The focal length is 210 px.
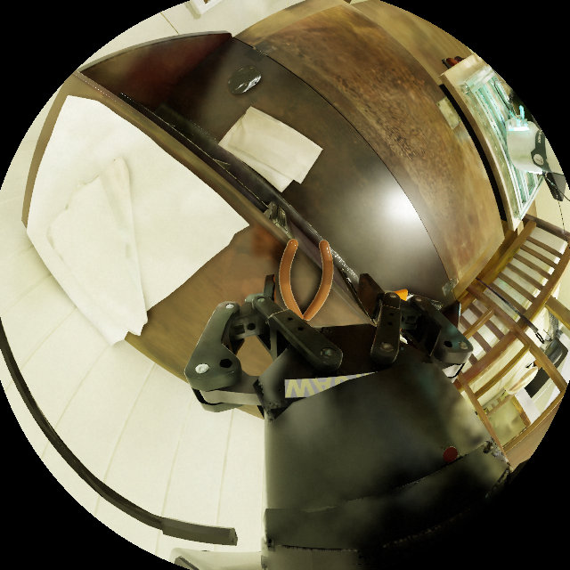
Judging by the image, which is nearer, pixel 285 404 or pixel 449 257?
pixel 285 404

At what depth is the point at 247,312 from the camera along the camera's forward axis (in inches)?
4.72

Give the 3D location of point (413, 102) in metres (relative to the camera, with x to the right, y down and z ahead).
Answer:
(0.302, -0.428, 0.281)

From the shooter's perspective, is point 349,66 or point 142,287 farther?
point 349,66

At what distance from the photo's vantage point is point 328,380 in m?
0.068

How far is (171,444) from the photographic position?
0.204 m

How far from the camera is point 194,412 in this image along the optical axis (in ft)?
0.897

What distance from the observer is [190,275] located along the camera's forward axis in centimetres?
19.3

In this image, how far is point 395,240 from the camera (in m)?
0.439

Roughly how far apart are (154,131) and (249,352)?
265mm

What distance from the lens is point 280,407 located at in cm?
6.2

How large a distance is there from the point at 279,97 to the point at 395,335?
0.453 meters

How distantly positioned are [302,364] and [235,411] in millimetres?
343

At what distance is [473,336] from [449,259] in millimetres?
680

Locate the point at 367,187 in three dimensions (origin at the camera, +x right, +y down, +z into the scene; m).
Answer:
(0.176, -0.208, 0.384)

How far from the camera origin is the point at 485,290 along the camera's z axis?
83.0 centimetres

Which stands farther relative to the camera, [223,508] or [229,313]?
[223,508]
